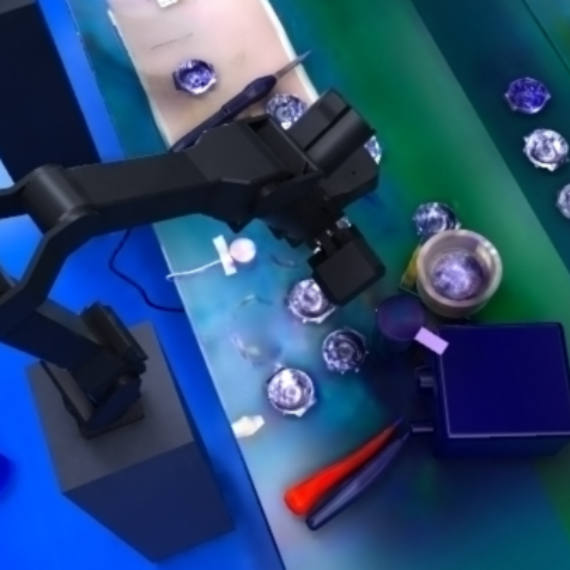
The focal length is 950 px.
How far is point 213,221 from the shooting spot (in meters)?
1.05

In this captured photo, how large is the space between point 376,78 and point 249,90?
155 millimetres

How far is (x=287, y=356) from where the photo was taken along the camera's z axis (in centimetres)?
98.9

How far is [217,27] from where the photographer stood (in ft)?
3.77

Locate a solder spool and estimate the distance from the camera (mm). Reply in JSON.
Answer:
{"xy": [397, 327], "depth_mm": 933}

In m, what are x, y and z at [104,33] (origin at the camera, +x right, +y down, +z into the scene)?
(-0.223, -0.311, 1.152)

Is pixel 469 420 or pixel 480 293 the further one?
pixel 480 293

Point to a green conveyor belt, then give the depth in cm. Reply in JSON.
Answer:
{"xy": [479, 47], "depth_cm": 113.5}

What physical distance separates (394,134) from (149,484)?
0.48m

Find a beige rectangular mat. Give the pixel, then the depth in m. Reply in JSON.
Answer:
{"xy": [245, 23], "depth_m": 1.151}

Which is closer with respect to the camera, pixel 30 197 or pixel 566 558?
pixel 30 197

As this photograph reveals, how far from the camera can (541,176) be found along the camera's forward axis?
3.499 ft

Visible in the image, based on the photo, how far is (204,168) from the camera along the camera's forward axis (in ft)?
2.34

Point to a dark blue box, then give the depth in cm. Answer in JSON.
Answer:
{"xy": [467, 393], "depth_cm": 87.7}

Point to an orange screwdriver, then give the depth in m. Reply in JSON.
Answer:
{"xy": [307, 491], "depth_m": 0.912}

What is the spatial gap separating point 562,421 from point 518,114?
397mm

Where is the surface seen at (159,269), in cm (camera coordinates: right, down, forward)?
(-22.6, -2.8, 170.6)

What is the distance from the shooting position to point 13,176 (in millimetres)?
1493

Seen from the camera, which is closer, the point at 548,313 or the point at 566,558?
the point at 566,558

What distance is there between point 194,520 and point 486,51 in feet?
2.41

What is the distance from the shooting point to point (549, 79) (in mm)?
1116

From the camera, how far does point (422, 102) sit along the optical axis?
1104 mm
